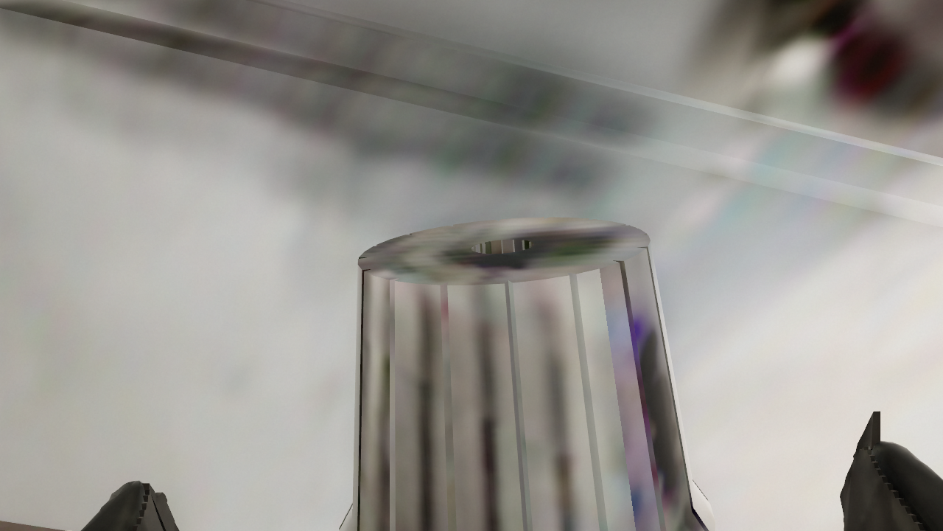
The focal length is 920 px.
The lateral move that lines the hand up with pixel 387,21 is 15 mm to the left.
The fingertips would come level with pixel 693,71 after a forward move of 53 mm.
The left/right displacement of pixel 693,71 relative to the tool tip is 27 mm to the right.
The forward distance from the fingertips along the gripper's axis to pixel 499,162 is 50 mm.
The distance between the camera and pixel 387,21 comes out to 127 mm.
